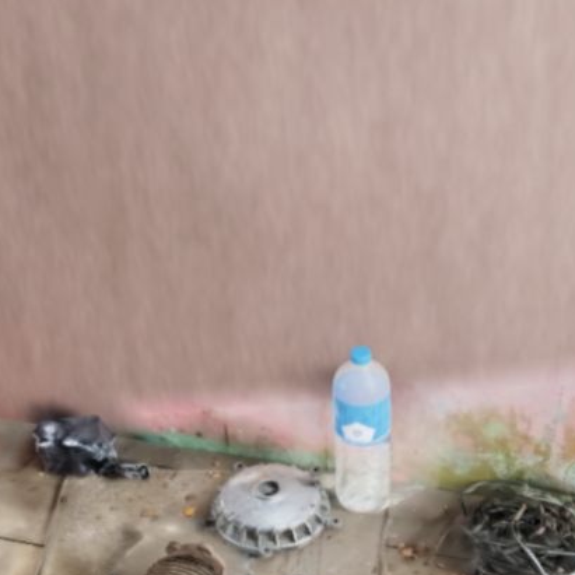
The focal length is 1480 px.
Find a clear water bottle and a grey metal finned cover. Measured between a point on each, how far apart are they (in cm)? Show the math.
Clear water bottle: at (370, 434), depth ≈ 229.2 cm
Grey metal finned cover: at (234, 498), depth ≈ 239.9 cm
Difference across the image ≈ 23.4 cm
Depth difference = 239.9 − 229.2 = 10.7 cm
Distance = √(difference across the image² + depth difference²) = √(23.4² + 10.7²) = 25.7 cm
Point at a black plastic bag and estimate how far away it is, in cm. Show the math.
Location: (70, 456)
Opposite edges: (90, 473), (93, 415)
Apparent size = √((93 − 90)² + (473 − 415)²) = 58 px
Actual size ≈ 10.2 cm
Distance = focal length × actual size ÷ apparent size = 1480 × 10.2 ÷ 58 = 260.3 cm
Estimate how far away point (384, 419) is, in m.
2.288
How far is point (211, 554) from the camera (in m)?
2.225
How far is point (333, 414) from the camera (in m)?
2.318
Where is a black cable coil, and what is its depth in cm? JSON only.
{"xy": [547, 558], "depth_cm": 228.7}
